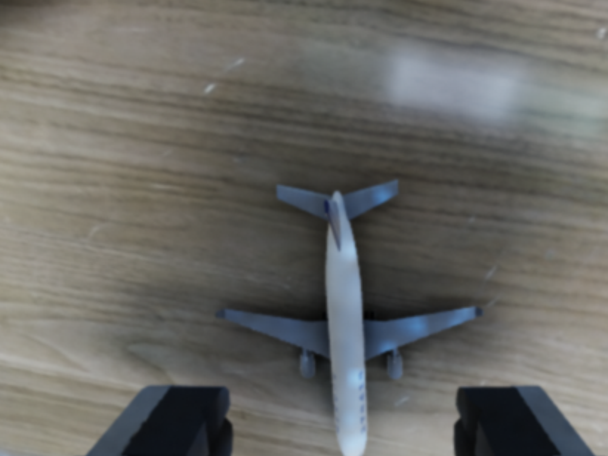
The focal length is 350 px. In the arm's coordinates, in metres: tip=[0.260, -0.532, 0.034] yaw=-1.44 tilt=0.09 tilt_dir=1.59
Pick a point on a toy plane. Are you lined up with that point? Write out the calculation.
Toy plane: pixel (343, 304)
Where the gripper would land: (366, 252)
Gap right in the image ~ -0.009 m
Gap up in the image ~ -0.015 m
Image right, in the arm's axes = (cos(yaw), sin(yaw)) = (cos(-1.44), sin(-1.44)) = (0.130, -0.991)
Image up, in the arm's axes = (-sin(yaw), cos(yaw)) = (0.991, 0.130)
Move = gap right * image right + gap up * image up = -0.009 * (0.130, -0.991) + (-0.015) * (0.991, 0.130) = (-0.016, 0.007) m
Target = tip + move = (0.260, -0.532) + (-0.016, 0.007) = (0.244, -0.525) m
Distance to move = sqrt((-0.016)**2 + 0.007**2) = 0.017 m
Lined up (within 0.02 m)? 0.017 < 0.02, so yes
